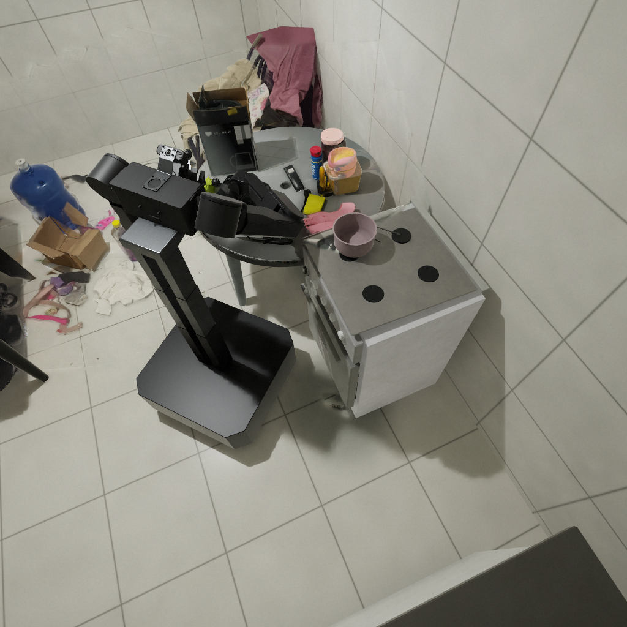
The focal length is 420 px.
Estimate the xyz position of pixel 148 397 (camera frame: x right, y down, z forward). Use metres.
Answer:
(-0.772, 0.391, 1.941)

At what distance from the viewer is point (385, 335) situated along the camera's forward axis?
4.604ft

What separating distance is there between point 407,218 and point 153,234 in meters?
0.950

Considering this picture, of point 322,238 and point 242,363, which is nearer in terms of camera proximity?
point 322,238

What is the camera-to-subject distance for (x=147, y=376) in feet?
6.550

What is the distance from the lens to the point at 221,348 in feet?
6.124

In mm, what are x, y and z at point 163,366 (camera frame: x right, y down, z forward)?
(-729, 258, 2021)

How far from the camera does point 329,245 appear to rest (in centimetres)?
158.8

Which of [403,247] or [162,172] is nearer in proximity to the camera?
[162,172]

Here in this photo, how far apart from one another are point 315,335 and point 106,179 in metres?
1.147

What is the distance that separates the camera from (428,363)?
1821mm

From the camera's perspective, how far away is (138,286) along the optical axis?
2.540 metres

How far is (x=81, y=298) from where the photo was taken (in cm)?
250.7

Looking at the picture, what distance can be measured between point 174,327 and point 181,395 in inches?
14.91

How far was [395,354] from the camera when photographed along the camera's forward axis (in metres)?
1.551

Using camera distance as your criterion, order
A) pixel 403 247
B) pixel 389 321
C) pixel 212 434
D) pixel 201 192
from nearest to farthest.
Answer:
pixel 201 192 → pixel 389 321 → pixel 403 247 → pixel 212 434

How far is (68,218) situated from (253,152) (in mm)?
1602
